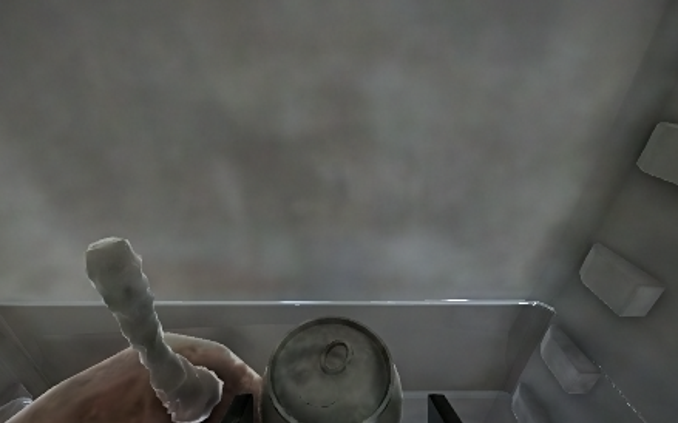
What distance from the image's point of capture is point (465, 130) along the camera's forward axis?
0.456 feet

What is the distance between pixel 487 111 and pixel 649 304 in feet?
0.372

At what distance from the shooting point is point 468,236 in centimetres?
16.7

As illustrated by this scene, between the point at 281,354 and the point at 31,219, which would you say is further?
the point at 31,219

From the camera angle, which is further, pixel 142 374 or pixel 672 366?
pixel 142 374

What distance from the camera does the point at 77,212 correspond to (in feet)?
0.507

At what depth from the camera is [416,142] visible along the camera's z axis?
14.1 cm

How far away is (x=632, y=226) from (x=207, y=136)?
20.5 centimetres

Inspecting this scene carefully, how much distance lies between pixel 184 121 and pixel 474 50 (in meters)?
0.129

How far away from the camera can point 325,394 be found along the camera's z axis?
114 mm

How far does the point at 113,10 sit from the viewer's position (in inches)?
4.52

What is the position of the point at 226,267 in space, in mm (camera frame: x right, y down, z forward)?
(-70, 35, 177)

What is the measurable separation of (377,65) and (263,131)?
0.058 metres

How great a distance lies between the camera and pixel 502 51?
124 mm

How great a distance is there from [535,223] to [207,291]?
200 millimetres

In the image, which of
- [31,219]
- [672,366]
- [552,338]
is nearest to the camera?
[672,366]

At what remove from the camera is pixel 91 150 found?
0.140 metres

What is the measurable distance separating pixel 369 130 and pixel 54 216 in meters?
0.174

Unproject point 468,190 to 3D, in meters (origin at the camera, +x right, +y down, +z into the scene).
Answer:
(0.066, -0.011, 0.153)

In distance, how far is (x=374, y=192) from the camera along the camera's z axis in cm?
15.3

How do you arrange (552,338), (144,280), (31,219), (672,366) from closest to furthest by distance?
1. (144,280)
2. (672,366)
3. (31,219)
4. (552,338)

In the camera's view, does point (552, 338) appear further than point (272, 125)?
Yes

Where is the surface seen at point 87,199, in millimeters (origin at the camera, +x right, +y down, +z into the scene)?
(-133, -6, 151)
